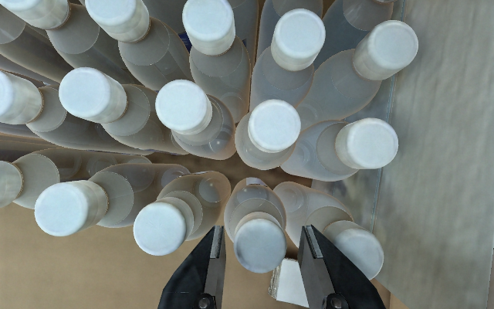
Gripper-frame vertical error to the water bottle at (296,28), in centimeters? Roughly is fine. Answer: 11 cm up
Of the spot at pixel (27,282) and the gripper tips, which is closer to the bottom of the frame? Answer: The spot at pixel (27,282)
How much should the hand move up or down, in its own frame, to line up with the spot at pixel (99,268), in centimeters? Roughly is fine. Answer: 20 cm down
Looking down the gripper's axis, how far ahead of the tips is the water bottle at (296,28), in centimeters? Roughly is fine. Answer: 6 cm
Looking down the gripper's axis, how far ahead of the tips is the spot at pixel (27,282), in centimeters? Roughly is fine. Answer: 11 cm
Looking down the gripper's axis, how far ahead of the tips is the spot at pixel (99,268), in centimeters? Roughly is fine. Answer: 12 cm
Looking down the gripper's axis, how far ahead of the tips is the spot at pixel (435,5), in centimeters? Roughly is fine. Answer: 8 cm
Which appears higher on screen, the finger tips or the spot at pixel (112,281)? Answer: The finger tips
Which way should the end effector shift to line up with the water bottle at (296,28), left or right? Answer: Right
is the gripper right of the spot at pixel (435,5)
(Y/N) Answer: N
